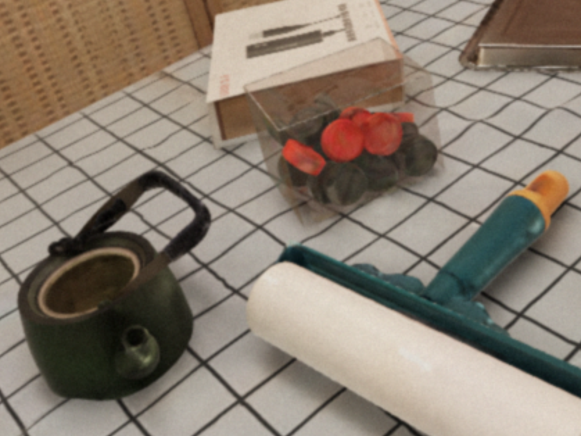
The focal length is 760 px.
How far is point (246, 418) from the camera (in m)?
0.399
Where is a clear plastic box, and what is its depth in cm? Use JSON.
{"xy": [345, 104], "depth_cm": 49.7}
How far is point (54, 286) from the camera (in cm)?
46.1
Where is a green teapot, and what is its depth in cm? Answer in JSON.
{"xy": [100, 318], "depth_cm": 40.4}
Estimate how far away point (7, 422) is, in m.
0.427
